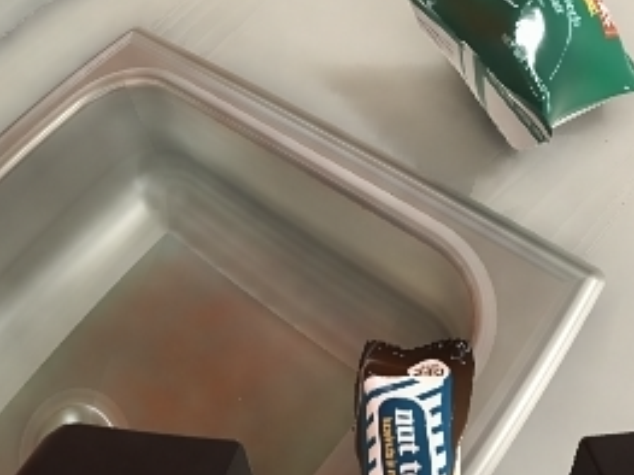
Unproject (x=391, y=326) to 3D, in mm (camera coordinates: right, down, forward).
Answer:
(45, 55, 348)

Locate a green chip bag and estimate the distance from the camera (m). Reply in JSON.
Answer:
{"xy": [529, 22], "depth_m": 0.237}

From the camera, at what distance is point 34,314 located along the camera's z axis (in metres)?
0.40

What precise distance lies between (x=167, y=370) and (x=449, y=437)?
267 millimetres

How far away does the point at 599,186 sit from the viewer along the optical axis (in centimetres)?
27.0

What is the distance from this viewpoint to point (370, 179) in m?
0.29

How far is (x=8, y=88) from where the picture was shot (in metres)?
0.39

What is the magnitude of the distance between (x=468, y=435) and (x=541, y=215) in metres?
0.12

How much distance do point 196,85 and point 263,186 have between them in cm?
7.8

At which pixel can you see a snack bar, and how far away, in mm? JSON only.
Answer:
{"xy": [420, 389], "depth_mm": 150}

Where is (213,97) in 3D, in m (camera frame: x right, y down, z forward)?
(-0.065, -0.084, 0.341)

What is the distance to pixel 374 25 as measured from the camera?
0.36 metres

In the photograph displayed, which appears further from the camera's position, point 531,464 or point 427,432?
point 531,464

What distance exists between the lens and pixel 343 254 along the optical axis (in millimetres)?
348

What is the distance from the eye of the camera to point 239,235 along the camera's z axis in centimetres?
40.8

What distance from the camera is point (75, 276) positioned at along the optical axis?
41.0 cm

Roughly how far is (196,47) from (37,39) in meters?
0.16

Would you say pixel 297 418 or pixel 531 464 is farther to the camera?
pixel 297 418

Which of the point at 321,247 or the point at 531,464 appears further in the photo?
the point at 321,247
